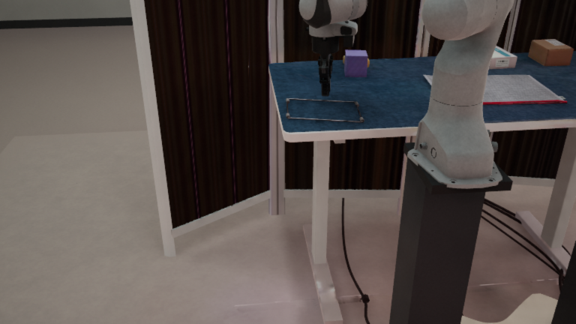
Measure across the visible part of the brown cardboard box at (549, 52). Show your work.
Physical size ≈ 14.8 cm
Edge pixels: (528, 52), (572, 52)
Size in pixels = 572 - 528 = 44 px
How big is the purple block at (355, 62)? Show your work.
Physical size ≈ 9.1 cm
Edge pixels: (355, 50), (355, 77)
Size in pixels = 77 - 50 = 27 px
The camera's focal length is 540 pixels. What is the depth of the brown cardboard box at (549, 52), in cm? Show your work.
Distance from the camera = focal length * physical size / size in pixels = 540 * 14.8 / 44 = 181.6 cm
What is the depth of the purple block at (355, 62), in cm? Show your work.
Distance from the camera = focal length * physical size / size in pixels = 540 * 9.1 / 27 = 182.0 cm
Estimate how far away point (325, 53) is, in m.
1.465
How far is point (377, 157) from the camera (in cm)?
222.4
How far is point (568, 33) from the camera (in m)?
2.086
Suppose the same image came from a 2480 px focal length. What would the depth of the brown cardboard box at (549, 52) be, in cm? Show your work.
Distance from the camera = focal length * physical size / size in pixels = 2480 * 14.8 / 44 = 834.2 cm
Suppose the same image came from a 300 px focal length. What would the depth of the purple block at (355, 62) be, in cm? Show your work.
Distance from the camera = focal length * physical size / size in pixels = 300 * 9.1 / 27 = 101.1 cm
